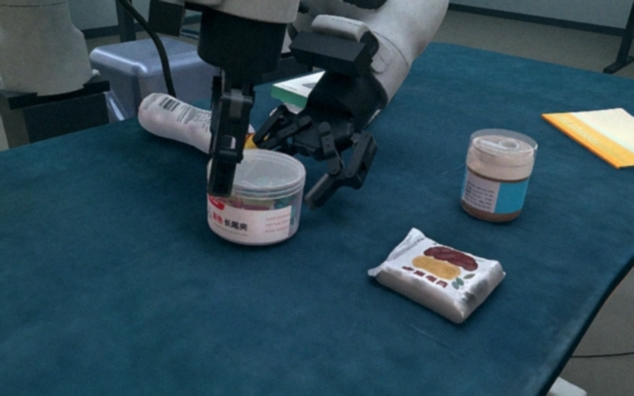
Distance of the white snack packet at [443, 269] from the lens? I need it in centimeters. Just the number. 48.7
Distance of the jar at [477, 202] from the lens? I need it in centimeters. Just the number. 60.8
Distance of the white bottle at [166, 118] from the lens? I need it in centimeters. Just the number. 75.0
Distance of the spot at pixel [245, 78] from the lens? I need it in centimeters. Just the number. 47.3
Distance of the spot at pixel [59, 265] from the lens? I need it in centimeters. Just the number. 51.3
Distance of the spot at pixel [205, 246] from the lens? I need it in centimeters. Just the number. 55.1
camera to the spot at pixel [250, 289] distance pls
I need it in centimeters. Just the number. 49.2
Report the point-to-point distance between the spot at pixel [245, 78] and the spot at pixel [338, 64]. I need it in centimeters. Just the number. 13.2
